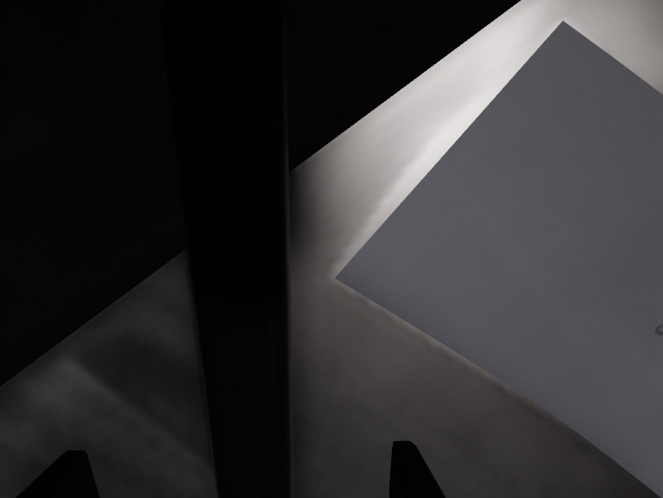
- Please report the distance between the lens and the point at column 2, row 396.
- Roughly 19.3 centimetres.
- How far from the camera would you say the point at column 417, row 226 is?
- Roughly 16.4 centimetres.
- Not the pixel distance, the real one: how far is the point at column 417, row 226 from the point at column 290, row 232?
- Roughly 3.0 centimetres.
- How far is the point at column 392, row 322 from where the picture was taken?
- Roughly 18.2 centimetres.
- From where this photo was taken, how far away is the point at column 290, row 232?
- Roughly 16.9 centimetres.
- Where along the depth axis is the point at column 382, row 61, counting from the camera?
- Roughly 17.7 centimetres.
